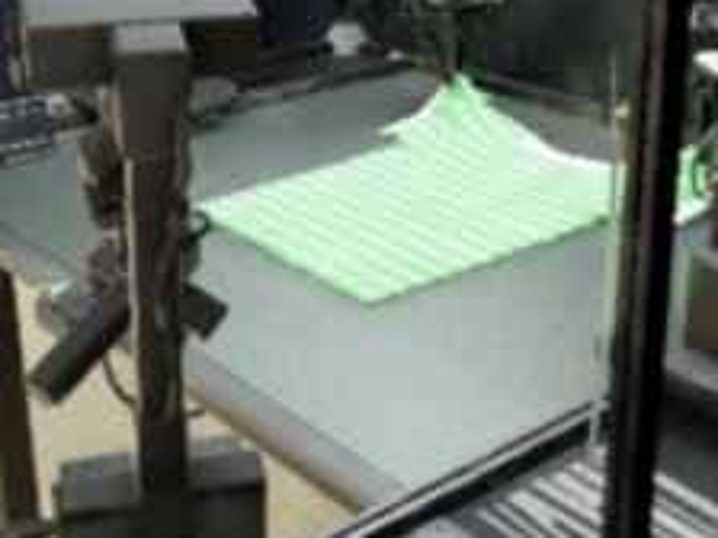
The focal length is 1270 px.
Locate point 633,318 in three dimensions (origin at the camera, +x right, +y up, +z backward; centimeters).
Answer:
(14.1, -2.5, -65.0)

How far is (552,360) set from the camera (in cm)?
104.5

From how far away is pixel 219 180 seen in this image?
4.772 feet

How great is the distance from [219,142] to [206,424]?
97.9 centimetres

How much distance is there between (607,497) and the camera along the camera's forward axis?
0.693 meters

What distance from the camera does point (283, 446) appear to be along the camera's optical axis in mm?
952

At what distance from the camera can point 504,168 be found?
146.0 centimetres

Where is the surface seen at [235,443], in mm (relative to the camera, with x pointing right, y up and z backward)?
(-64, -90, -677)

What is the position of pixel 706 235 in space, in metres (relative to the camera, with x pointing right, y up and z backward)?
(0.274, 0.027, -0.989)

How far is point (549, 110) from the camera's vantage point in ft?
5.533

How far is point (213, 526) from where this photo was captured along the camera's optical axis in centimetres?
64.8

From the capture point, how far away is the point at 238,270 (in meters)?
1.224

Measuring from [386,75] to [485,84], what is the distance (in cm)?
16.0

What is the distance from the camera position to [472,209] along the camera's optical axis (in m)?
1.342
